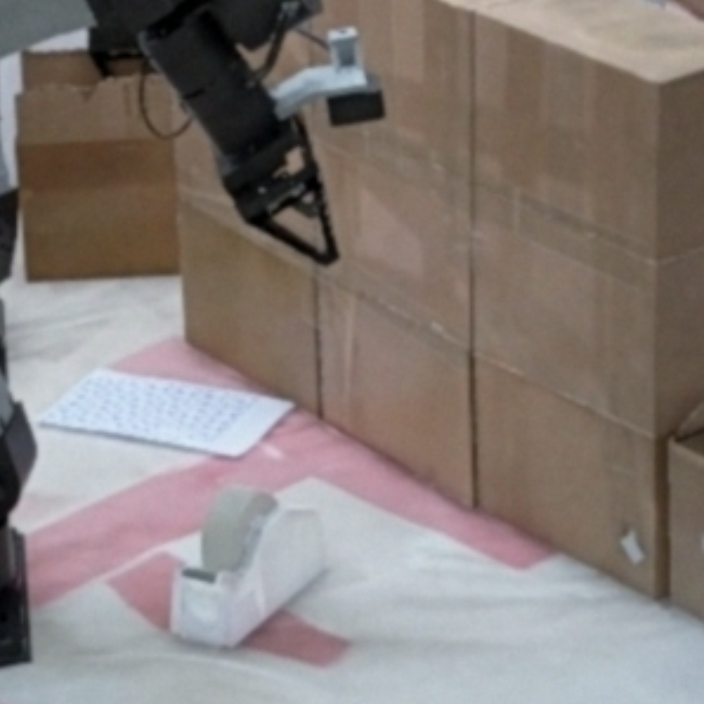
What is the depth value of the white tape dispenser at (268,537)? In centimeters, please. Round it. Maybe 284 cm.
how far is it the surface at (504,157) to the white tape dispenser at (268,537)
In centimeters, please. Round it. Looks like 34 cm.
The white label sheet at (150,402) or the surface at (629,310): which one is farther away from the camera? My answer is the white label sheet at (150,402).
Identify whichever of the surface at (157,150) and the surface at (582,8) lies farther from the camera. The more distant is the surface at (157,150).
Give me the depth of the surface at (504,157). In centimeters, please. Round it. About 284 cm.
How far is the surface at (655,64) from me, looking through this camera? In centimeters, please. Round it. That's 270 cm.
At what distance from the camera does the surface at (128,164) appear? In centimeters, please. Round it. I'd estimate 341 cm.
